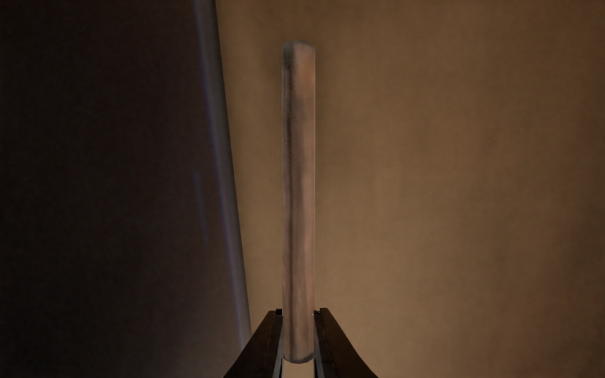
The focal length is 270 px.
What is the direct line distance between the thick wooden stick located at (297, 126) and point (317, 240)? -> 0.073 metres.
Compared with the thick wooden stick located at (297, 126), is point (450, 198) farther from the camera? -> Yes.
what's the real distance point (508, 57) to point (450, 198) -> 0.062 metres.
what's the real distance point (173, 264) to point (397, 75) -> 0.106 metres.
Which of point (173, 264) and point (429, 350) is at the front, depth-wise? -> Point (173, 264).
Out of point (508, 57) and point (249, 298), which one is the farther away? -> Point (249, 298).
